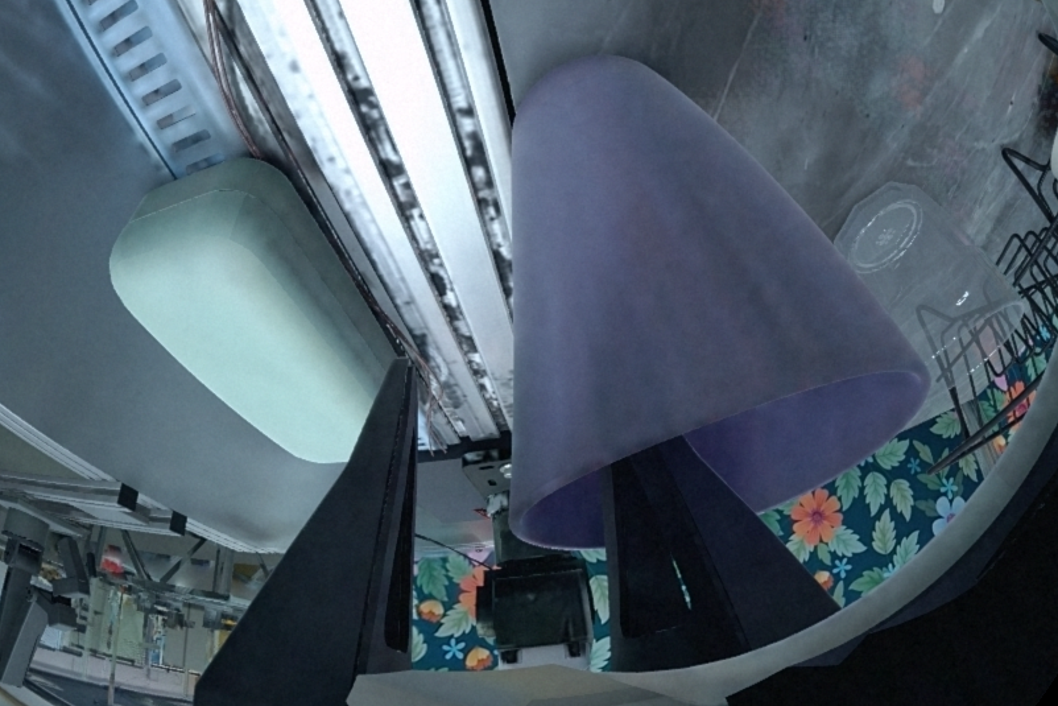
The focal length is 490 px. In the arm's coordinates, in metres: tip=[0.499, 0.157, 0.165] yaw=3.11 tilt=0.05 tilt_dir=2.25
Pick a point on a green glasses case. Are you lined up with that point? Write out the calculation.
Green glasses case: at (242, 267)
Where the gripper would land: (484, 148)
Gap right in the image ≈ -0.076 m
Gap up in the image ≈ -0.005 m
Image right, in the arm's axes = (cos(yaw), sin(yaw)) = (cos(3.11), sin(3.11)) = (-1.000, 0.032)
Image up, in the arm's axes = (-sin(yaw), cos(yaw)) = (-0.032, -1.000)
Move = gap right × image right + gap up × image up = -0.076 × (-1.000, 0.032) + (-0.005) × (-0.032, -1.000) = (0.076, 0.003) m
Goal = tip + move = (0.499, 0.157) + (0.076, 0.003) = (0.575, 0.160) m
Distance to move = √(0.076² + 0.003²) = 0.076 m
Lined up (within 0.02 m)? 0.076 ≥ 0.02, so no
